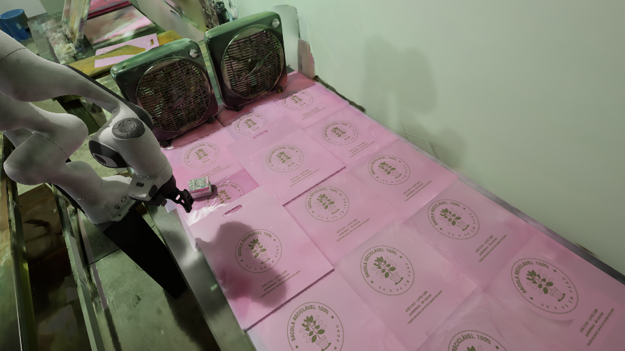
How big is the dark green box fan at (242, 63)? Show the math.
Actual size ≈ 36.1 cm
Endpoints: (213, 72), (284, 51)
Apparent size = sqrt((284 - 213)^2 + (72 - 51)^2) = 74 px
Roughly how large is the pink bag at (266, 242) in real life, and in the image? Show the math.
Actual size ≈ 32.0 cm
Endpoints: (215, 278), (296, 223)
Apparent size = sqrt((296 - 215)^2 + (278 - 223)^2) = 98 px
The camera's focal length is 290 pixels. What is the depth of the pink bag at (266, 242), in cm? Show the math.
Distance from the camera = focal length * actual size / apparent size = 290 * 32.0 / 98 = 94.7 cm
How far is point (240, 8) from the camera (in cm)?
181.5
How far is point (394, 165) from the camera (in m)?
1.150
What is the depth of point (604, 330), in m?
0.747
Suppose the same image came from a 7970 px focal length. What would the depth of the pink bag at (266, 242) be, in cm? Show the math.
Distance from the camera = focal length * actual size / apparent size = 7970 * 32.0 / 98 = 2602.4 cm
